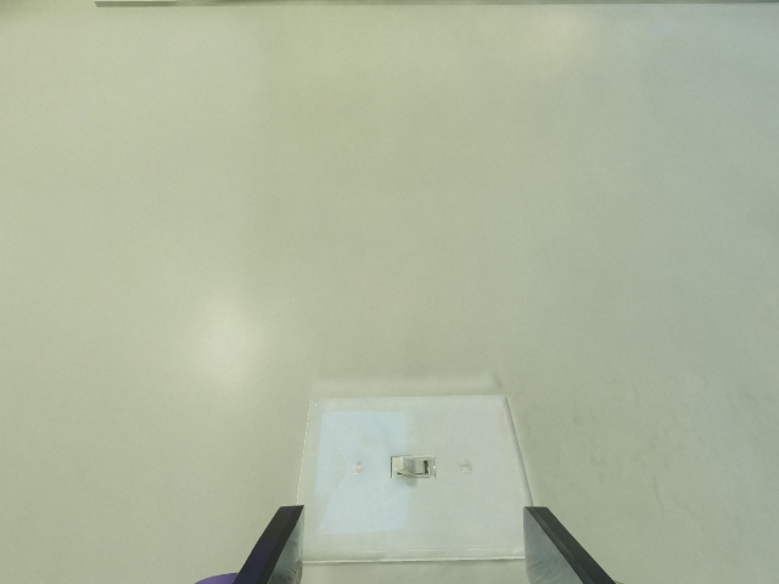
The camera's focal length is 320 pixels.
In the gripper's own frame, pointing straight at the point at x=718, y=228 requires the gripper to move up.
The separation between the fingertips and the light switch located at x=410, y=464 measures 6.9 centimetres.
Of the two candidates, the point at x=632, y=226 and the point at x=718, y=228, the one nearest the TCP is the point at x=632, y=226.
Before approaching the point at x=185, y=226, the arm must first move 20.3 centimetres left and 16.7 centimetres up.
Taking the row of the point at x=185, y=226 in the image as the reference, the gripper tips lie below it.
